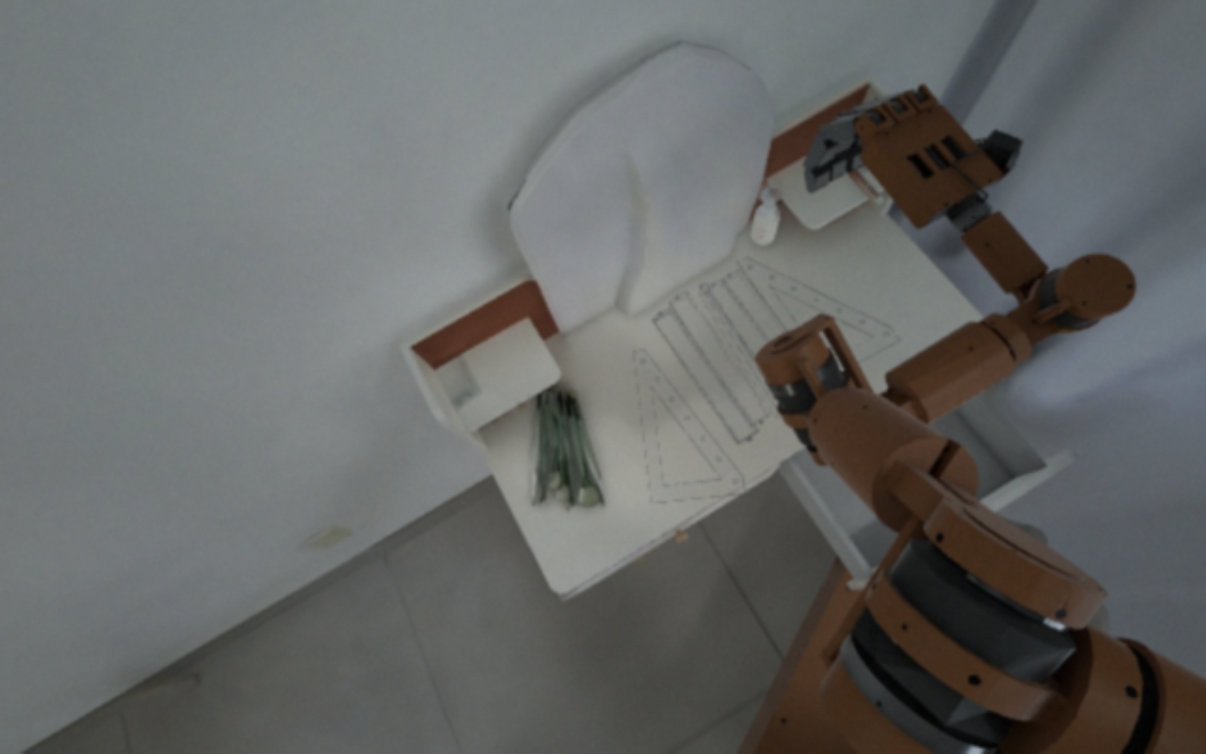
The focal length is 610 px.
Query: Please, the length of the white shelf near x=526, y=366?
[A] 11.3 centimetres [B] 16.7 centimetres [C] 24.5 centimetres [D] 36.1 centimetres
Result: [B]
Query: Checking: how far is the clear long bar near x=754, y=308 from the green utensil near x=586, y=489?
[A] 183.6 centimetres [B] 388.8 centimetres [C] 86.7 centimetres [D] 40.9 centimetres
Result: [D]
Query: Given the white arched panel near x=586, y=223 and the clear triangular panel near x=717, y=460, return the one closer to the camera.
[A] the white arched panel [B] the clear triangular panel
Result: [A]
